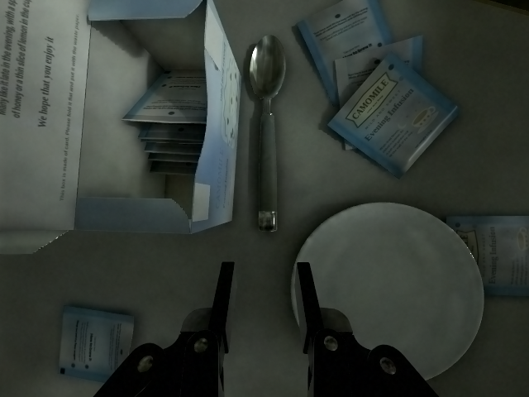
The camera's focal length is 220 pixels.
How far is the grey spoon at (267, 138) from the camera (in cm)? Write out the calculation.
True size ≈ 16.6 cm
Endpoints: (267, 34), (267, 231)
Size in the image = 231 − 34 = 197 px
Depth = focal length × true size ÷ size in the image = 220 × 16.6 ÷ 197 = 18.5 cm
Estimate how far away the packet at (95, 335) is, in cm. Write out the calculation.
True size ≈ 6.6 cm
Endpoints: (88, 380), (99, 311)
Size in the image = √((99 − 88)² + (380 − 311)²) = 70 px
Depth = focal length × true size ÷ size in the image = 220 × 6.6 ÷ 70 = 20.7 cm
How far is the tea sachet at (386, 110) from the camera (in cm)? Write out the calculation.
True size ≈ 7.2 cm
Endpoints: (359, 87), (428, 146)
Size in the image = √((428 − 359)² + (146 − 87)²) = 91 px
Depth = focal length × true size ÷ size in the image = 220 × 7.2 ÷ 91 = 17.4 cm
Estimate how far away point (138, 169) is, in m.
0.162
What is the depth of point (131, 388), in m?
0.069
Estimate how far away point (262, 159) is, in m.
0.181
